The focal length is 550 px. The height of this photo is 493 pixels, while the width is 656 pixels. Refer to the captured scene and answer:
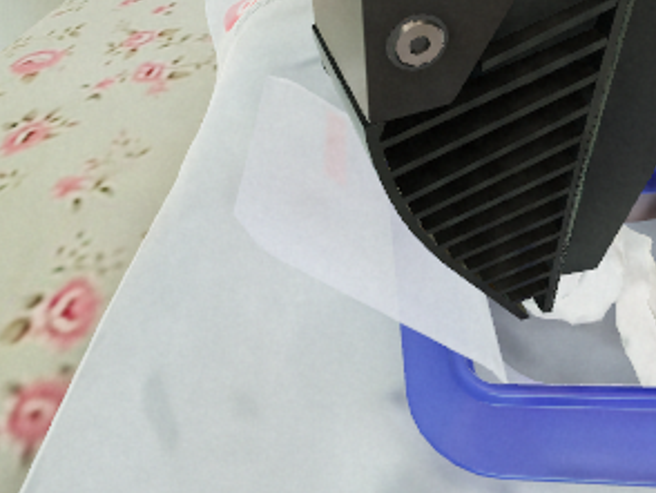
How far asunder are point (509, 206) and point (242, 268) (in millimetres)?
55

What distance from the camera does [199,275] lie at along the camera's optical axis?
106 mm

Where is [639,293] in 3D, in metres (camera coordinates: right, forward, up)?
(0.050, 0.100, -0.006)

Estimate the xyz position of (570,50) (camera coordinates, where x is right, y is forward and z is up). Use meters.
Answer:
(0.022, 0.051, 0.018)

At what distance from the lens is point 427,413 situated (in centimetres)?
8.7

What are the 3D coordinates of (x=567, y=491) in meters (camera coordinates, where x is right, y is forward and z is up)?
(0.029, 0.080, -0.029)

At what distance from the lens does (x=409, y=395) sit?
0.09 meters

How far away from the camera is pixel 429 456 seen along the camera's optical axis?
84 mm

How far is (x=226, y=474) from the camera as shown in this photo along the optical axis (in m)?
0.09

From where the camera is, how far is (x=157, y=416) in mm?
93

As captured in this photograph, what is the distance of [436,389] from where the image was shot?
8.9 centimetres

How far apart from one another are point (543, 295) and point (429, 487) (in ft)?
0.10

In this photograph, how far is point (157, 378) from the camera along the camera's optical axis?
0.10 metres

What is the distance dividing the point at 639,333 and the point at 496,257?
0.04 metres

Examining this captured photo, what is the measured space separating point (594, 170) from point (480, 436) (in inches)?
1.52

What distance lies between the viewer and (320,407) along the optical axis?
0.09 metres

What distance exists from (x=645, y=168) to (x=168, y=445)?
78mm

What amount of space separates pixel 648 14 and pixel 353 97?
0.03m
